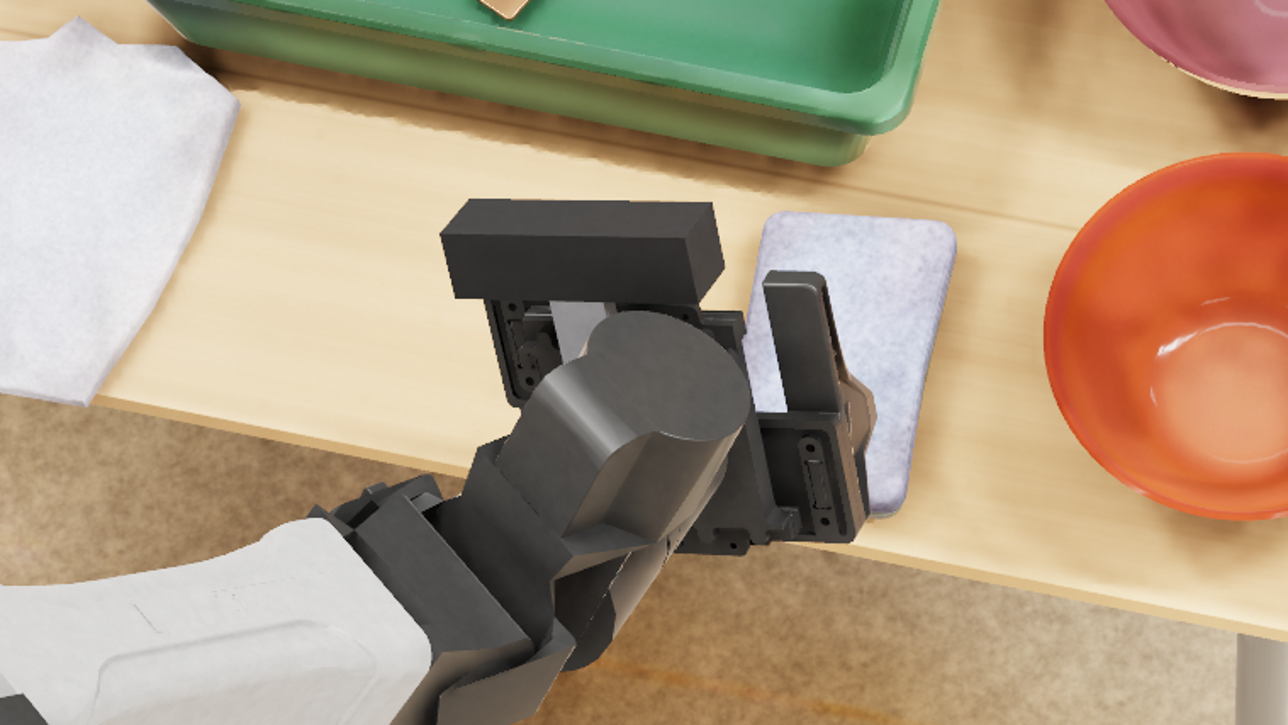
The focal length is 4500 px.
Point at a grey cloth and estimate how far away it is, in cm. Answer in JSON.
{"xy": [17, 179], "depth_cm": 174.9}
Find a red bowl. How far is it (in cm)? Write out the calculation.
Pixel: (1253, 359)
Opposite edges: (1244, 152), (1244, 519)
Size in pixels = 519 - 152 = 367 px
Real size ~ 13.8 cm
Distance = focal length * real size / size in pixels = 4500 * 13.8 / 367 = 169.2 cm
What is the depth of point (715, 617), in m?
2.154
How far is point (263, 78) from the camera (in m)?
1.766
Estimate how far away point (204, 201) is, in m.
1.746
